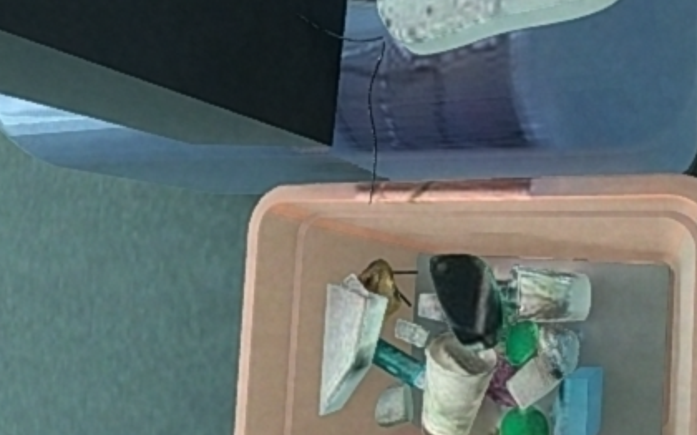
i need the depth for the spot at pixel (253,251)
Roughly is fine.
Approx. 20 inches
How far into the scene is the spot at pixel (297,377), counting from the camera? Roughly is fine.
Approx. 21 inches
Please estimate how far the spot at pixel (669,377) lies from the spot at pixel (294,414). Roughly is fine.
Approx. 17 inches
how far away is the spot at pixel (669,377) from the camera in this shot
Roughly is fine.
Approx. 20 inches
